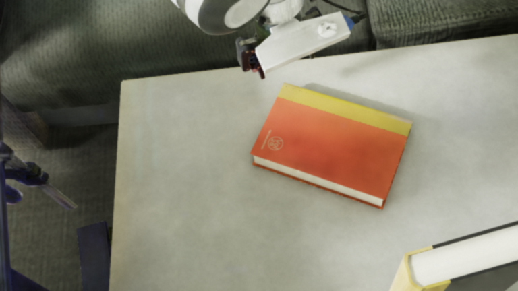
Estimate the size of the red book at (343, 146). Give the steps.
True span ≈ 24.2 cm
Endpoints: (266, 119), (398, 165)
Span in pixels = √((398 - 266)² + (165 - 119)²) = 140 px
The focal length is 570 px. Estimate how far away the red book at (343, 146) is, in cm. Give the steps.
Distance = focal length · true span / span in pixels = 570 · 24.2 / 140 = 98.5 cm
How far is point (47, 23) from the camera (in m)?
1.254
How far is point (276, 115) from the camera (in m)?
1.019
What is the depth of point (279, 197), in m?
0.991
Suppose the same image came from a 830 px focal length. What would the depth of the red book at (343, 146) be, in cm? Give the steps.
Distance = focal length · true span / span in pixels = 830 · 24.2 / 140 = 143.5 cm
